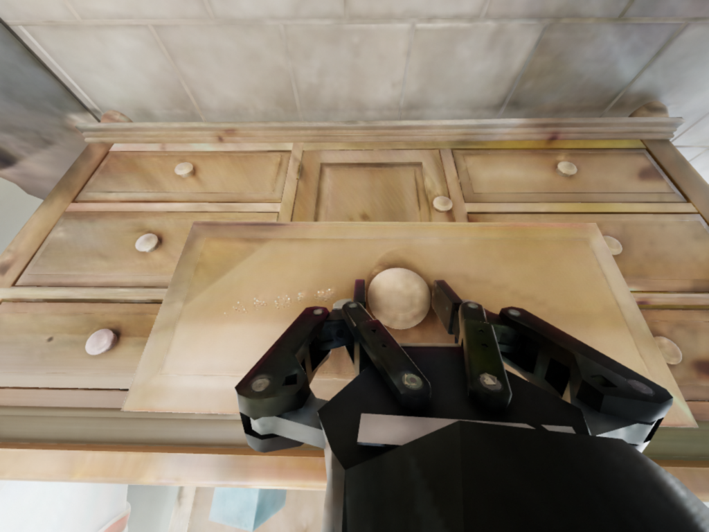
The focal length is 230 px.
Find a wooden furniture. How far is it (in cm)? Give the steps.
Pixel: (192, 186)
Edges: (91, 177), (285, 177)
Size in the image = 285 - 91 = 194 px
True size: about 52.2 cm
Depth = focal length * true size / size in the image = 230 * 52.2 / 194 = 61.9 cm
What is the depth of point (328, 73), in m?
0.624
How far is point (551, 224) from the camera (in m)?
0.215
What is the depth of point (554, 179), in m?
0.585
